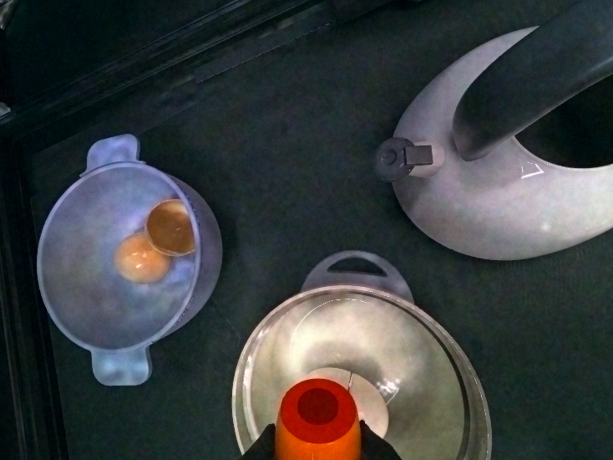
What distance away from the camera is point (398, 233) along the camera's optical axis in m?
0.170

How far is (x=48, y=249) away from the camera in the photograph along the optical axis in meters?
0.159

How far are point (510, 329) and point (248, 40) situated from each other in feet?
0.964

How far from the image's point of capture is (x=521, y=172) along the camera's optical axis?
0.101 metres

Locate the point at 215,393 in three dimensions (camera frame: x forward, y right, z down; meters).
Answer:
(0.183, -0.071, 0.127)

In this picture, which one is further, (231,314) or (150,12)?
(150,12)

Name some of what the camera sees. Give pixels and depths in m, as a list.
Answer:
- light blue pot (89,280): 0.179 m

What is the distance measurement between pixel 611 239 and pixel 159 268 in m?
0.303

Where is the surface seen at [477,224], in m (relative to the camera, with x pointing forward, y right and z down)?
(0.119, 0.084, -0.003)

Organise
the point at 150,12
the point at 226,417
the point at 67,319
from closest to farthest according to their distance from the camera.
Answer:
1. the point at 67,319
2. the point at 226,417
3. the point at 150,12

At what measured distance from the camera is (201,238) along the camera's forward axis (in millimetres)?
141

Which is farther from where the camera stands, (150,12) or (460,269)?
(150,12)

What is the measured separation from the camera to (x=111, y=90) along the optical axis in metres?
0.220

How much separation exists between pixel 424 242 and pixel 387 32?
0.528ft

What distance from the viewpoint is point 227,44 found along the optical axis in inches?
8.12

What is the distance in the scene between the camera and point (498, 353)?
0.153 m

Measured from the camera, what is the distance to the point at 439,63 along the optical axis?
17.4 centimetres

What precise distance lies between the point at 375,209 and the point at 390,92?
0.089 metres
